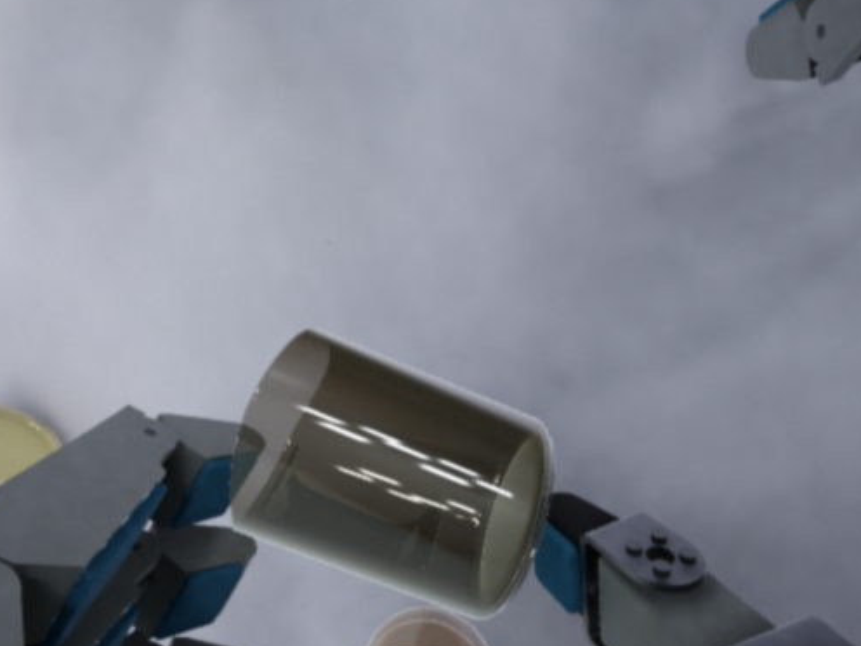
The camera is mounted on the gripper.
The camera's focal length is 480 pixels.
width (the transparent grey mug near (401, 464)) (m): 0.09
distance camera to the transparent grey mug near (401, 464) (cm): 13
